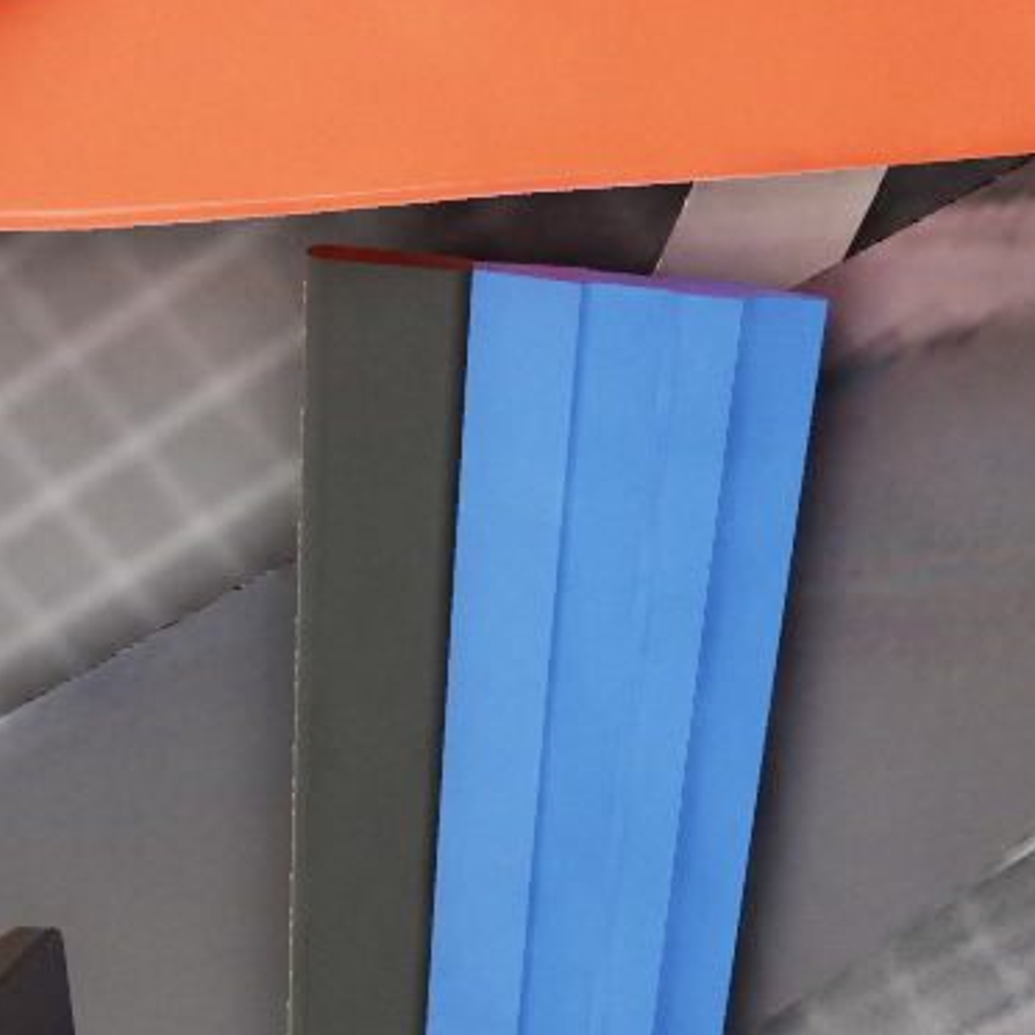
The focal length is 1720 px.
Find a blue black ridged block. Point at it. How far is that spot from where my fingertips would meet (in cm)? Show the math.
Where the fingertips would meet: at (584, 1020), depth ≈ 11.3 cm
Blue black ridged block: at (446, 688), depth ≈ 15.3 cm
Forward = object depth - fingertip depth = 15.3 - 11.3 = 4.0 cm
Right of the fingertips ≈ -1.3 cm
Down from the fingertips ≈ -1.8 cm
Total distance = sqrt(forward^2 + right^2 + down^2) = sqrt(4.0^2 + (-1.3)^2 + (-1.8)^2) = 4.6 cm
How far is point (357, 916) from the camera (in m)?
0.162
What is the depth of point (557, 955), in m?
0.164
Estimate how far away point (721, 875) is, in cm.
16.1
